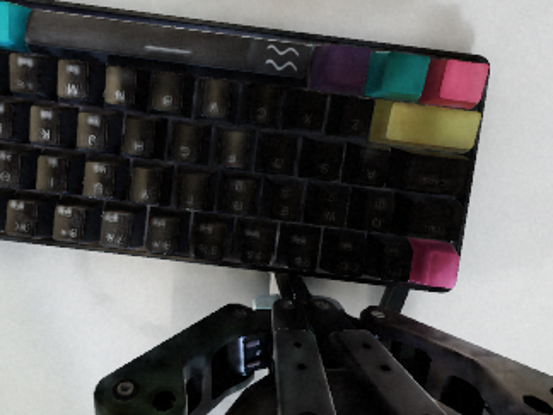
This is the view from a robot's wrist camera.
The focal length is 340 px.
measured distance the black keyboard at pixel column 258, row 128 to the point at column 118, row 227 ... 7.3 centimeters
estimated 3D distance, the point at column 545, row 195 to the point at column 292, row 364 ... 17.7 centimeters
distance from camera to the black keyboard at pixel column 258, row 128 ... 15.1 centimeters
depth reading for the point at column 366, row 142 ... 15.8 centimeters
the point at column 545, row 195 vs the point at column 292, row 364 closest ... The point at column 292, row 364
